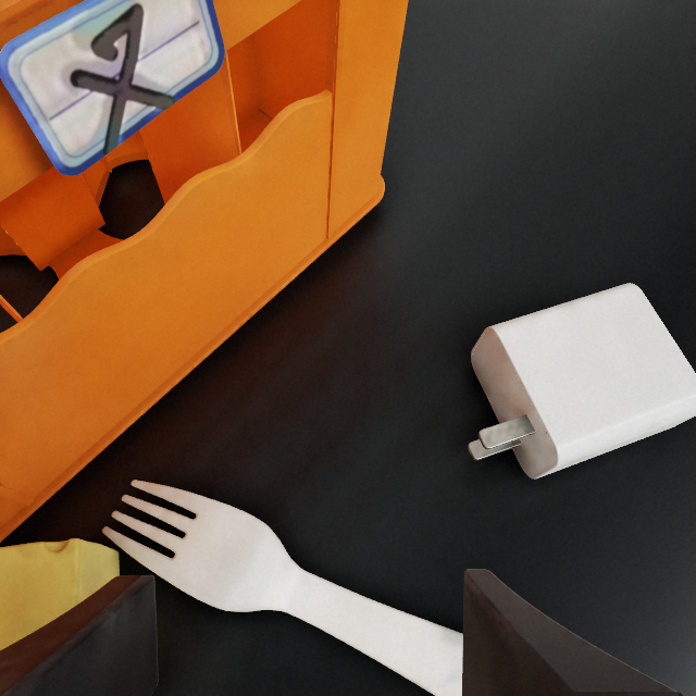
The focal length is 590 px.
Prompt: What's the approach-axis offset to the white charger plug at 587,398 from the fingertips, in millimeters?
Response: 59mm or so.

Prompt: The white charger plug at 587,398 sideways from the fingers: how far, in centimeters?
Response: 7.6cm right or so.

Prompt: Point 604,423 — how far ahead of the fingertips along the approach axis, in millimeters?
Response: About 56mm.

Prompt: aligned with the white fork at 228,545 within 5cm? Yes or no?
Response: yes

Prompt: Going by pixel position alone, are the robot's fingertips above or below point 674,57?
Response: The robot's fingertips appear below point 674,57 in the image.

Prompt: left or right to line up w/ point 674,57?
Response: Right.

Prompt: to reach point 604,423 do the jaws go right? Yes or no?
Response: yes

